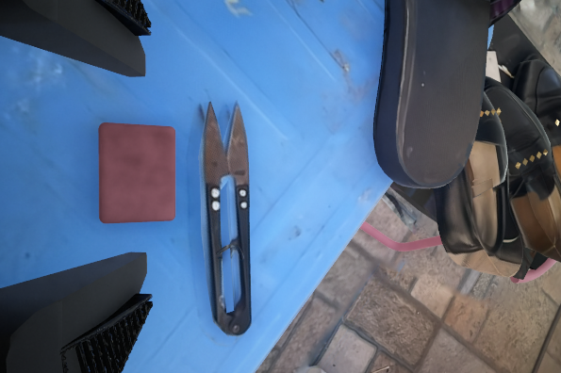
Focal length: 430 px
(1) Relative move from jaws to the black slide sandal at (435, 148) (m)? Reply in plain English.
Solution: The black slide sandal at (435, 148) is 0.148 metres to the right, 0.014 metres up and 0.136 metres forward.
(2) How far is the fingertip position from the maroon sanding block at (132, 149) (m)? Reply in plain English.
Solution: My estimate: 0.033 metres.
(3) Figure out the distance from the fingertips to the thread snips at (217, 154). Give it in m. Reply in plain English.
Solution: About 0.057 metres straight-line.
